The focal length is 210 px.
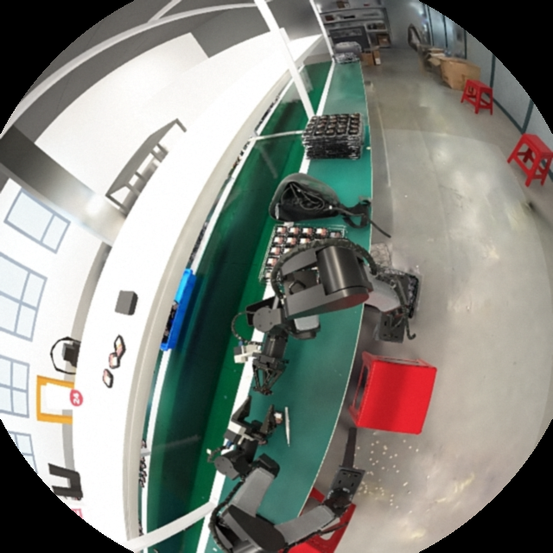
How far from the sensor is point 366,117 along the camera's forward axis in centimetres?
95.3

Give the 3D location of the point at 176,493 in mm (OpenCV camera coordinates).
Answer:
(-461, 1004, 539)

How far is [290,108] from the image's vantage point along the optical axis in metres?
1.30

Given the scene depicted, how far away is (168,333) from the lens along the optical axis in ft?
2.78

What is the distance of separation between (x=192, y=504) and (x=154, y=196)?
125.3 centimetres

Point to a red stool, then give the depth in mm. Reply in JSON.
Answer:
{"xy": [390, 390], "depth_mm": 688}

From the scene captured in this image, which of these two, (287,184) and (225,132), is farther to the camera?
(287,184)

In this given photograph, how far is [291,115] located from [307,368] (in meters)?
1.57

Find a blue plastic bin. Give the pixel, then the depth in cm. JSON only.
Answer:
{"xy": [183, 300], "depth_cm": 86.6}

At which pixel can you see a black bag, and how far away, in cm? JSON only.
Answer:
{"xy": [316, 199], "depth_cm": 73.8}

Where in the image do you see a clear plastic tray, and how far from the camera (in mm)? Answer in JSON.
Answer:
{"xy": [334, 229], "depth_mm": 731}

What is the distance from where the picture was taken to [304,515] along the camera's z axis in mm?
256

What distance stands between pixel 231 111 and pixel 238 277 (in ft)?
2.17

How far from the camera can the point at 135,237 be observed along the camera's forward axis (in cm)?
50.5

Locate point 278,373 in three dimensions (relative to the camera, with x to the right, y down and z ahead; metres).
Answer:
(0.006, 0.255, 0.522)

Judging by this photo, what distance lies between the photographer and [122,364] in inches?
13.59

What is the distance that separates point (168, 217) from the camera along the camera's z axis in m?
0.46

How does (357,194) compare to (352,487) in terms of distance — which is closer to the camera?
(352,487)

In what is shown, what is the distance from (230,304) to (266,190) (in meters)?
0.57

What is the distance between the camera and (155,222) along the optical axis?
480mm

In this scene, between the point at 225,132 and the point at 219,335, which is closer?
the point at 225,132
